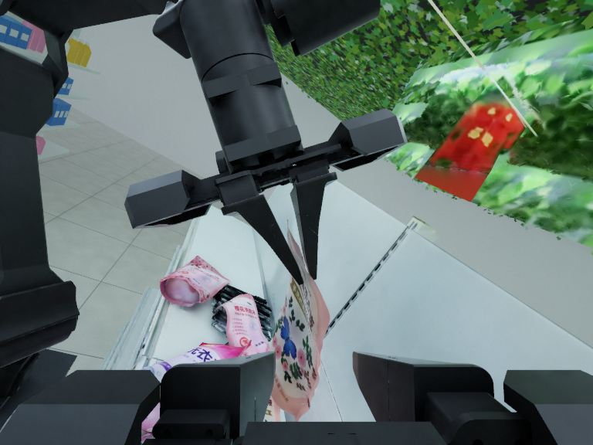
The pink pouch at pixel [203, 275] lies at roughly 680 mm from the camera.
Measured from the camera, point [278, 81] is 163 mm away.
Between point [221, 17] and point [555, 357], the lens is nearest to point [221, 17].
